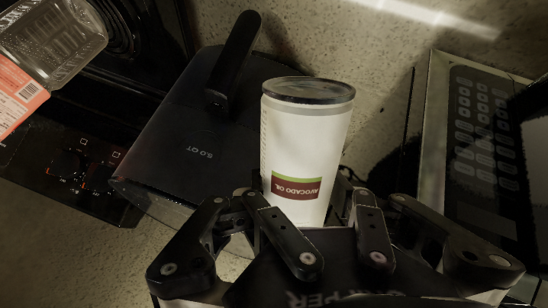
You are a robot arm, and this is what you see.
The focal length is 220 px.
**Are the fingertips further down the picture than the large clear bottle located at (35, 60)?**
yes

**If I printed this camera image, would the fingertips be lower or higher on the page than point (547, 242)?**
higher

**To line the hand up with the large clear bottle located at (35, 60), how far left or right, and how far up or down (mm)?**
318 millimeters left, 91 millimeters up

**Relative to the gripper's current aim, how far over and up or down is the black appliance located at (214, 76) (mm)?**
79 millimeters left, 72 millimeters up

